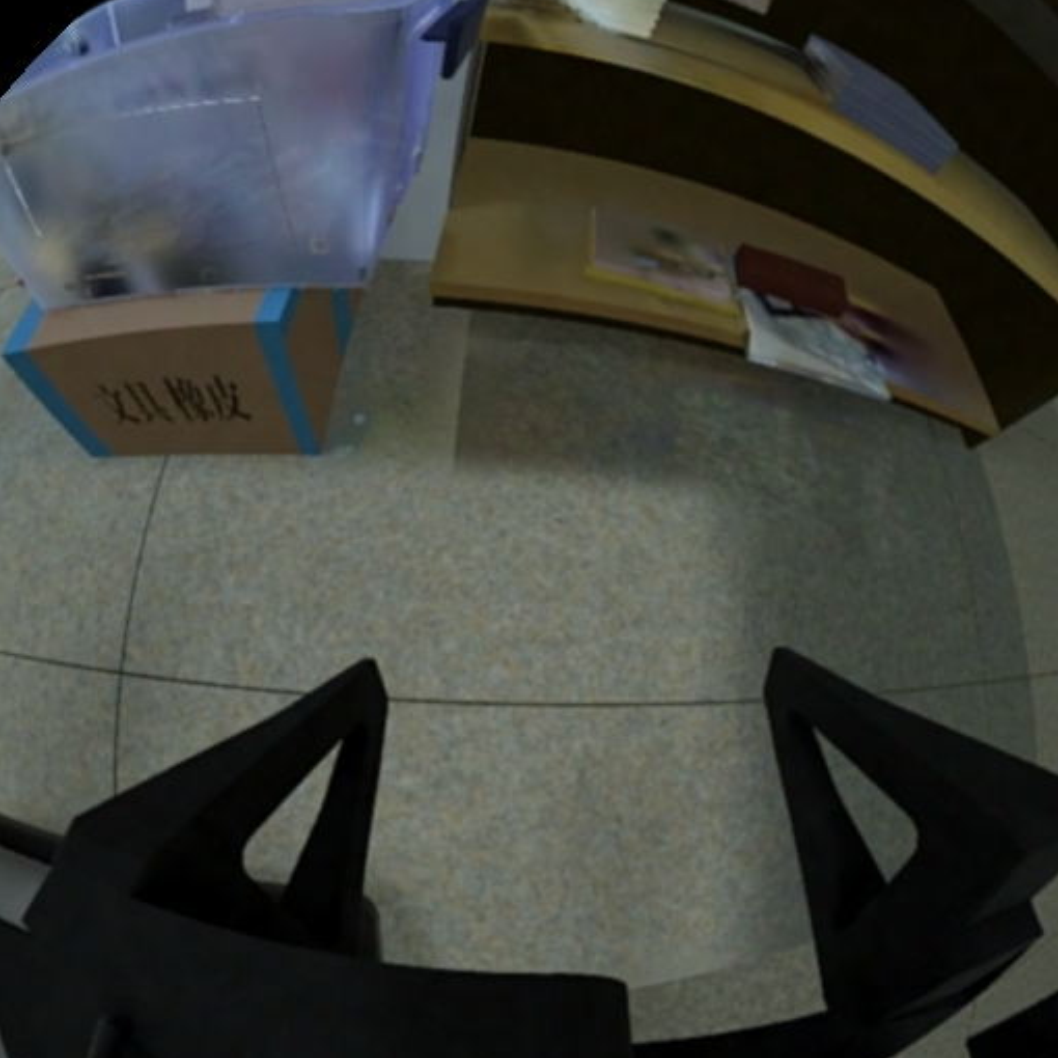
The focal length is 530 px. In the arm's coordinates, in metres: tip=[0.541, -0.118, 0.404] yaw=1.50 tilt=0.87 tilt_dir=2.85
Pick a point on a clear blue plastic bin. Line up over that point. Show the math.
Clear blue plastic bin: at (183, 166)
Going straight down, the gripper lands at: (474, 722)
Error right in the image: about -0.241 m
Error up in the image: about 0.307 m
Image right, in the arm's axes = (cos(yaw), sin(yaw)) = (cos(1.50), sin(1.50)) = (0.071, 0.997)
Image up, in the arm's axes = (-sin(yaw), cos(yaw)) = (-0.997, 0.071)
Move = error right * image right + error up * image up = -0.241 * (0.071, 0.997) + 0.307 * (-0.997, 0.071) = (-0.323, -0.218) m
Target = tip + move = (0.541, -0.118) + (-0.323, -0.218) = (0.218, -0.336) m
Distance to move = sqrt((-0.323)^2 + (-0.218)^2) = 0.390 m
Lined up before the move (within 0.02 m)? 0.390 >= 0.02, so no
